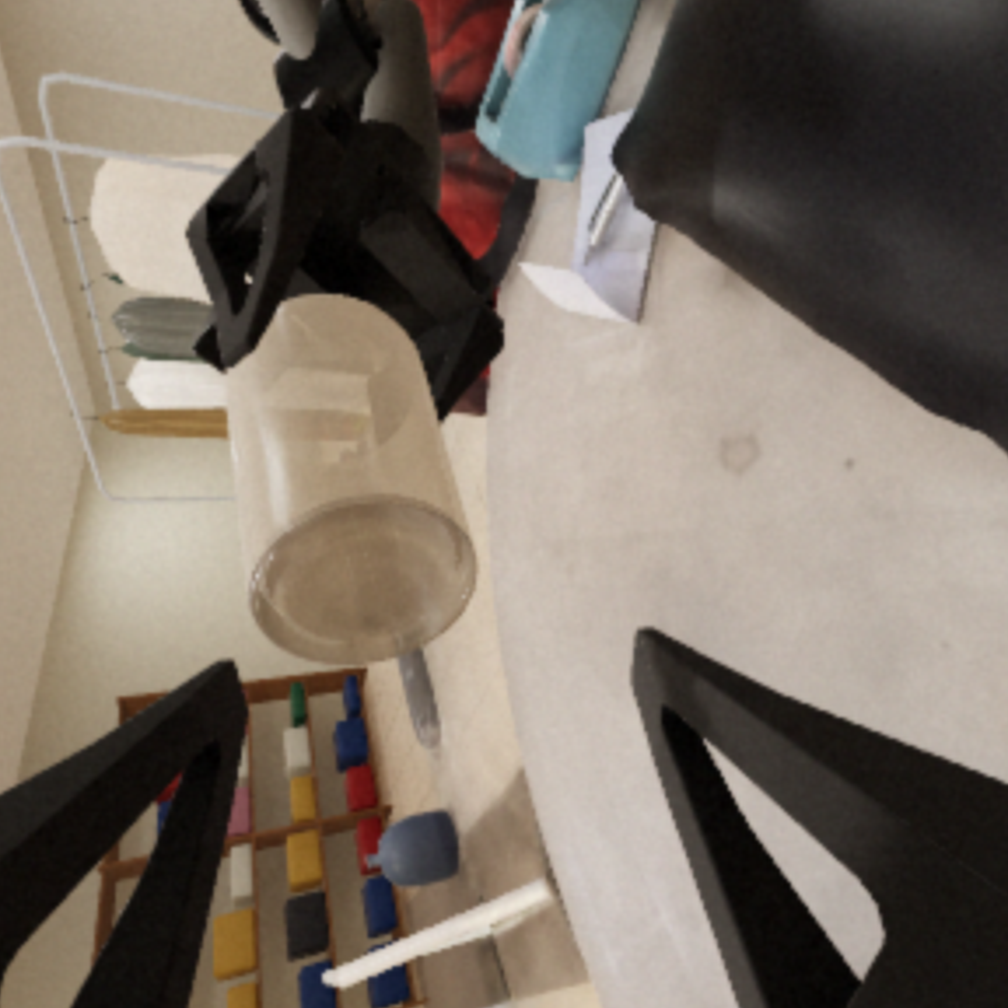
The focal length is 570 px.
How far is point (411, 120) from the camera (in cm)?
24.9
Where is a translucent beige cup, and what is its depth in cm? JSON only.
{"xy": [358, 432], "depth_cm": 13.3}
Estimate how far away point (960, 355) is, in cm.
15.8
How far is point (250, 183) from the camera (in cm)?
19.6
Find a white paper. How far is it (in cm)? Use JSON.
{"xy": [582, 292], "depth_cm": 35.0}
